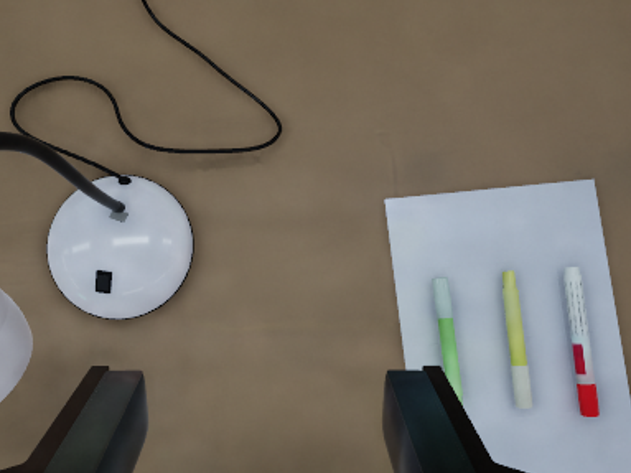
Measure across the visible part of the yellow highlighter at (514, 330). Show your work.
Actual size ≈ 9.0 cm
Edges: (507, 270), (519, 365)
Size in pixels = √((519 - 507)² + (365 - 270)²) = 96 px
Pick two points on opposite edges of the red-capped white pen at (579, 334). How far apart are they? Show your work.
Actual size ≈ 11.0 cm
Edges: (571, 267), (586, 383)
Size in pixels = √((586 - 571)² + (383 - 267)²) = 117 px
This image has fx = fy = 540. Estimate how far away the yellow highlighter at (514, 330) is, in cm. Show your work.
Depth = focal length × actual size / size in pixels = 540 × 9.0 / 96 = 50.6 cm
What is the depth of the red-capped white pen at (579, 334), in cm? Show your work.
Depth = focal length × actual size / size in pixels = 540 × 11.0 / 117 = 50.8 cm
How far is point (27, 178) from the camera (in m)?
0.538
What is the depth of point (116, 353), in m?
0.519
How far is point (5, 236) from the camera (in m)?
0.531
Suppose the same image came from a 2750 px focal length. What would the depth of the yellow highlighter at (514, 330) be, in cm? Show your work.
Depth = focal length × actual size / size in pixels = 2750 × 9.0 / 96 = 257.8 cm
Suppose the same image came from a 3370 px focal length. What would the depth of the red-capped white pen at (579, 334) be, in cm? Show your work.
Depth = focal length × actual size / size in pixels = 3370 × 11.0 / 117 = 316.8 cm
